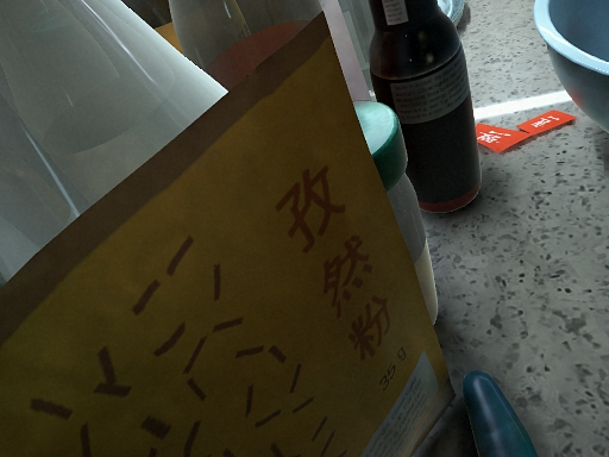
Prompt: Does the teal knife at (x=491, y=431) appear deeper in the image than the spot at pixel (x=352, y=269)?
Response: Yes.

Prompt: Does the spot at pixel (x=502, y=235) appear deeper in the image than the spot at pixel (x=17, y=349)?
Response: Yes.

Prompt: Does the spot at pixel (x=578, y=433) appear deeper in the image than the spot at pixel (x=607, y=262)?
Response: No.

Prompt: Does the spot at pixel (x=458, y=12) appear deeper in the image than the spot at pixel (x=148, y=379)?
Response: Yes.

